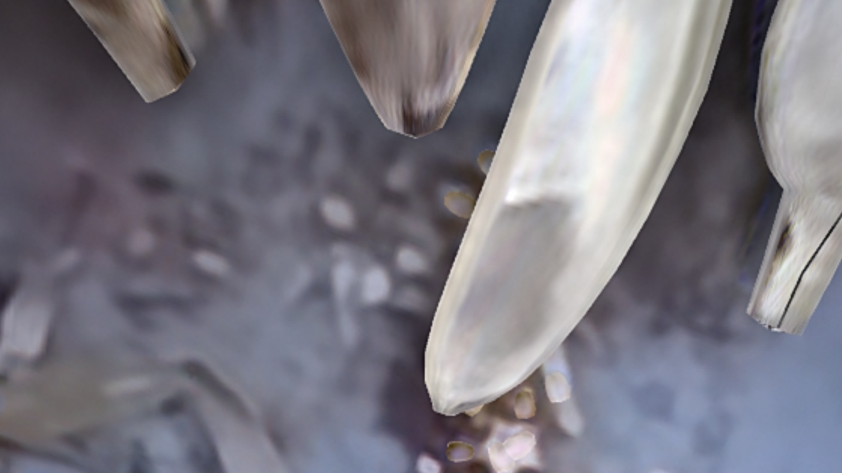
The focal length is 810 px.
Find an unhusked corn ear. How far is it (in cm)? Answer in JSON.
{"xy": [640, 77], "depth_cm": 17.8}
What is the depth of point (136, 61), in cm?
19.3
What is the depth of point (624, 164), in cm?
18.5
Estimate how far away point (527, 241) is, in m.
0.19
